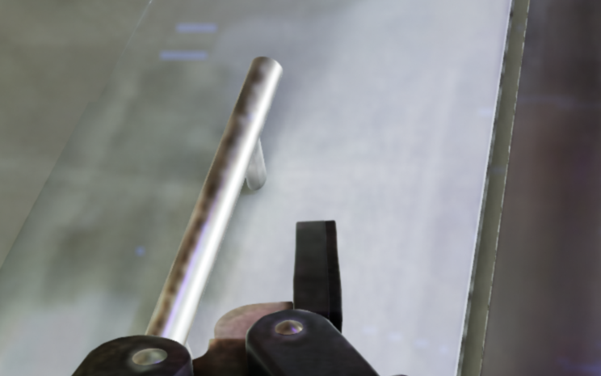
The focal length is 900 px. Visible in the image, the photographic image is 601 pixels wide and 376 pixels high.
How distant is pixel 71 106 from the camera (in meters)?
0.341

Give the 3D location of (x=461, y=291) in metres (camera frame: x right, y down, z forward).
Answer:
(0.048, 0.031, 0.268)

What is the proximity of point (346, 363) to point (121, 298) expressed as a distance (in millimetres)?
183

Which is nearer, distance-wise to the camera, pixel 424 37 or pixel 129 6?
pixel 424 37

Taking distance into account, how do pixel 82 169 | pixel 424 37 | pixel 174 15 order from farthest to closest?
1. pixel 174 15
2. pixel 424 37
3. pixel 82 169

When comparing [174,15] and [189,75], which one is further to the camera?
[174,15]

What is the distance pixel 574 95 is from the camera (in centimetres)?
30.3

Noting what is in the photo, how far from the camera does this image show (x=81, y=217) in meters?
0.306

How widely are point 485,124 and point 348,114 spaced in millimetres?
48

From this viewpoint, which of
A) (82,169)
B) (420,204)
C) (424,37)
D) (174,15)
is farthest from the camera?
(174,15)

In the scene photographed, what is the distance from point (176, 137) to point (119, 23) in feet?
0.236

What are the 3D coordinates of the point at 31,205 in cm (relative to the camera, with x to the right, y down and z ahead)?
(-9.2, 0.6, 31.2)

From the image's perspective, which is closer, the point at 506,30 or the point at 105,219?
the point at 105,219

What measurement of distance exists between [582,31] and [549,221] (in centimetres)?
8.8

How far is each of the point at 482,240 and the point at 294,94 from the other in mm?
87

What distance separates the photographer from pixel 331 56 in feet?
1.120

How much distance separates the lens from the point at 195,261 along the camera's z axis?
0.247 meters

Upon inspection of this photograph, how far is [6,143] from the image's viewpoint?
1.093 ft

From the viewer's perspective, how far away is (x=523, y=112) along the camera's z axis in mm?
301

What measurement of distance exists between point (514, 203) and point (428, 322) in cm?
4.7

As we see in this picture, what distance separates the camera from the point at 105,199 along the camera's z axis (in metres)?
0.310

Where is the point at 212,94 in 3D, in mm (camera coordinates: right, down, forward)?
(-32, -35, 336)

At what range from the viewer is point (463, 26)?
0.343 m
